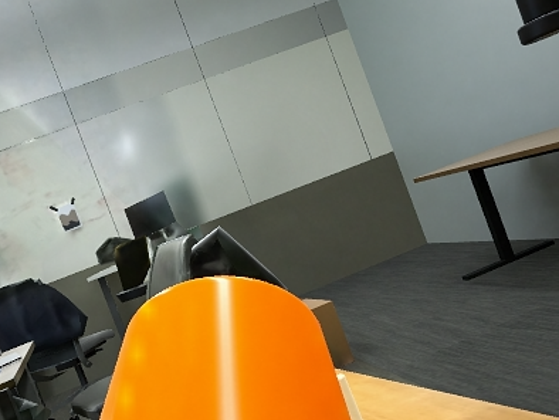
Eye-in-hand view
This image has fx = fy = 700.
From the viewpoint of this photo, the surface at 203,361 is 16 centimeters away.
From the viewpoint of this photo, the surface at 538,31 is 58 centimeters away.
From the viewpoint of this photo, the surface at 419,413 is 57 centimeters away.
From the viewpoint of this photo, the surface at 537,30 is 59 centimeters away.
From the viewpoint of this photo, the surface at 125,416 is 15 centimeters away.
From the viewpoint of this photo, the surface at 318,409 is 15 centimeters away.
